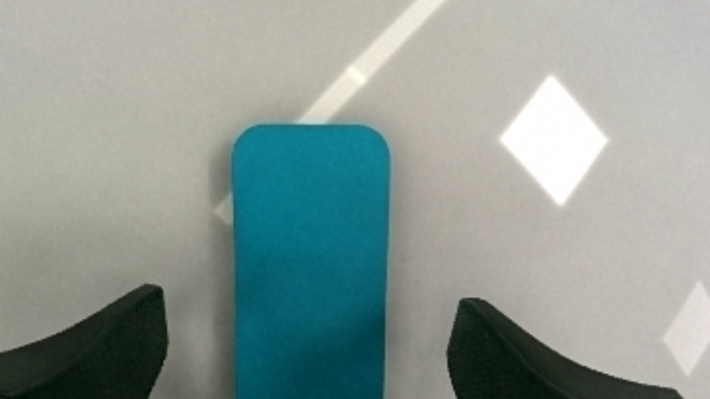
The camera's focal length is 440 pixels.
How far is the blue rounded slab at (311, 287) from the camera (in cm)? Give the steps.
Actual span ≈ 4.7 cm
Endpoints: (235, 287), (386, 287)
Apparent span = 386 − 235 = 151 px
Depth = focal length × actual span ÷ apparent span = 440 × 4.7 ÷ 151 = 13.7 cm
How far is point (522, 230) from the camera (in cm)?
15.0
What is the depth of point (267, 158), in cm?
13.2
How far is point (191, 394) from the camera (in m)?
0.147
